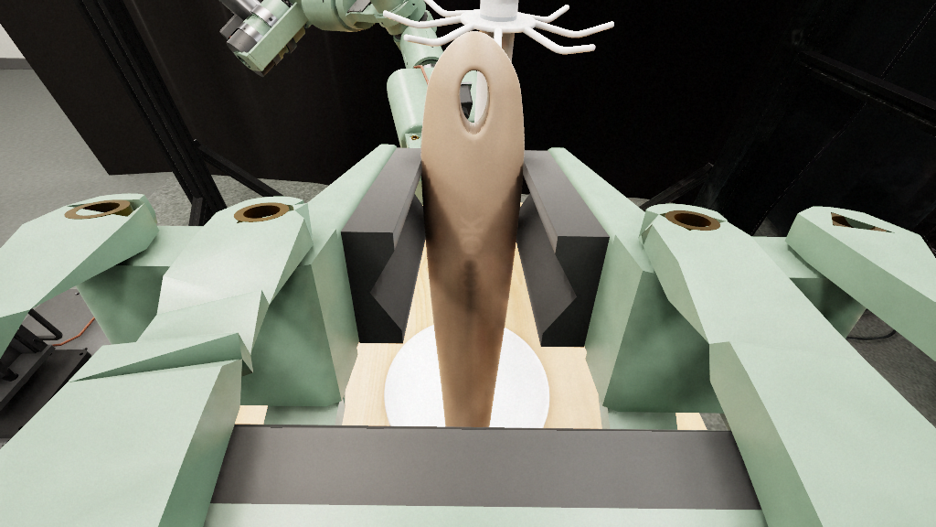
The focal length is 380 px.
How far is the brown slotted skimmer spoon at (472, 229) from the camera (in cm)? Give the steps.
Physical size: about 2.3 cm
Endpoints: (425, 229), (517, 229)
Size in pixels = 517 - 425 = 92 px
Distance from the camera = focal length * physical size / size in pixels = 380 * 2.3 / 92 = 9.5 cm
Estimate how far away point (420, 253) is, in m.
0.087
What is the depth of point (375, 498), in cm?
2.2
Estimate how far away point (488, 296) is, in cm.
10.0
